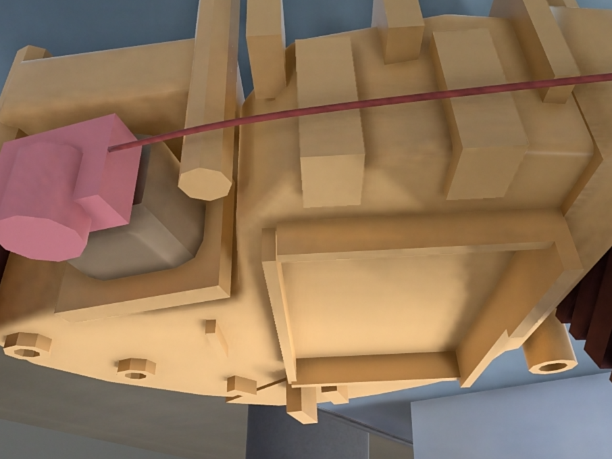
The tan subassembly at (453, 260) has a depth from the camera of 56 millimeters.
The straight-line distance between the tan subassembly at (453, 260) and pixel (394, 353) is 30 millimeters.
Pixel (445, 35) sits 45 millimeters from the camera.
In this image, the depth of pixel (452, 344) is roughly 78 millimeters.
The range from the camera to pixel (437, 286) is 61 millimeters.
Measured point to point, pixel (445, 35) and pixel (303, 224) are 21 millimeters apart.
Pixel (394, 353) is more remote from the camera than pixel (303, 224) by 33 millimeters.
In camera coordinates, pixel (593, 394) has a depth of 185 millimeters.
